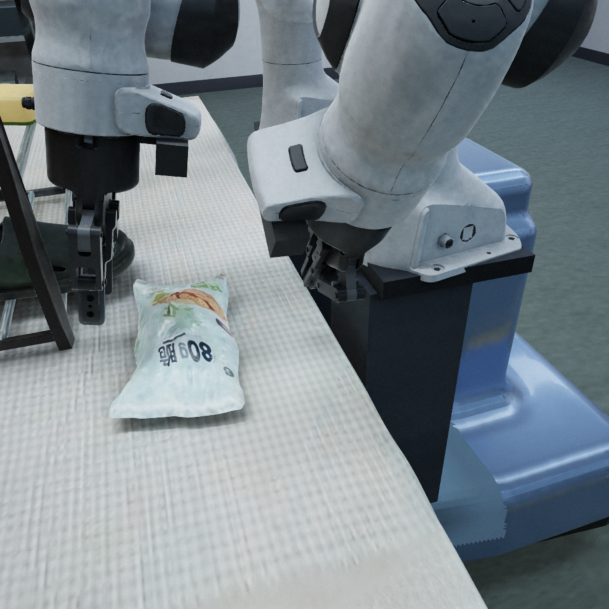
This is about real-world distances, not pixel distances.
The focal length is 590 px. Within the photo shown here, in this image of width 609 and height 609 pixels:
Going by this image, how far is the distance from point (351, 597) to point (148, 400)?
242 millimetres

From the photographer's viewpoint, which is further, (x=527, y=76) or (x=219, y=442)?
(x=219, y=442)

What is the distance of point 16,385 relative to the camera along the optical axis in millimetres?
578

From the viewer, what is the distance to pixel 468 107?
317mm

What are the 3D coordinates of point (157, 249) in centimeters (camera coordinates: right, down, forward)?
(-20.1, -7.5, 80.8)

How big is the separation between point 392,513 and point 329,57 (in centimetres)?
32.7

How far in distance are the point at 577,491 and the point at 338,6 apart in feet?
3.259

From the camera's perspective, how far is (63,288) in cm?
66.2

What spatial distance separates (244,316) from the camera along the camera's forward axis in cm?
67.0

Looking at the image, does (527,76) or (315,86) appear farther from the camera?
(315,86)

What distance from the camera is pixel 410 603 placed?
1.275 feet

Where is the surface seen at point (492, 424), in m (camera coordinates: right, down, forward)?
(0.357, 0.228, 1.123)

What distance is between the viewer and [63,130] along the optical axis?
45.2 centimetres

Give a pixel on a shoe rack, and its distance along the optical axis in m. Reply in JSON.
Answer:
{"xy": [22, 227], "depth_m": 0.540}

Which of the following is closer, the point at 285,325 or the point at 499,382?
the point at 285,325

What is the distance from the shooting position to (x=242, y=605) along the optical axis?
0.389 metres

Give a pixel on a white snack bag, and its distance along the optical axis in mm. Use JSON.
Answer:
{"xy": [197, 369], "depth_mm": 549}

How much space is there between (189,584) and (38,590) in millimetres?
102

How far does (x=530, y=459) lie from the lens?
3.454ft
